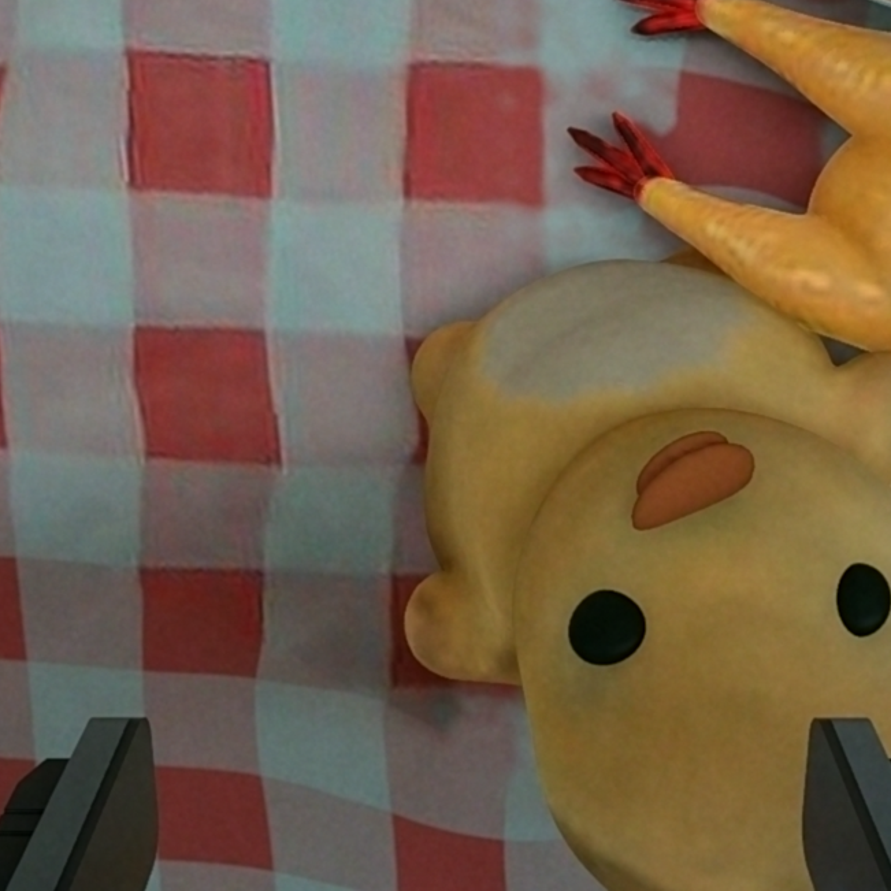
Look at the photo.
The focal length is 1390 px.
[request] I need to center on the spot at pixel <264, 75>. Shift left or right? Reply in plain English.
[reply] The answer is left.
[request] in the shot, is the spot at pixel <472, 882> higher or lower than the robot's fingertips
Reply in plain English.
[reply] In the shot, the spot at pixel <472, 882> appears lower than the robot's fingertips.
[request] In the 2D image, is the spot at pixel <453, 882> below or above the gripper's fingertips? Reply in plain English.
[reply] In the 2D image, the spot at pixel <453, 882> is below the gripper's fingertips.
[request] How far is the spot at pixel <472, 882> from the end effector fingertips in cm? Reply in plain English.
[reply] 32.2 cm, roughly.
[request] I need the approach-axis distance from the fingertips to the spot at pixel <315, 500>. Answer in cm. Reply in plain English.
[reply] Around 24.2 cm to go.
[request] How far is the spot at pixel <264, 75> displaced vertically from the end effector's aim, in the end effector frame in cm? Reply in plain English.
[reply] Approximately 6.1 cm up.
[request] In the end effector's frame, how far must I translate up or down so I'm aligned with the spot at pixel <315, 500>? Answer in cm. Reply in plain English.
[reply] You'd move 7.1 cm down.
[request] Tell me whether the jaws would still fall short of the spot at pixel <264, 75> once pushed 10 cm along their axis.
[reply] yes
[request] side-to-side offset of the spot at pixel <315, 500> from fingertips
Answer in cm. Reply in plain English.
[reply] Just about 5.3 cm left.
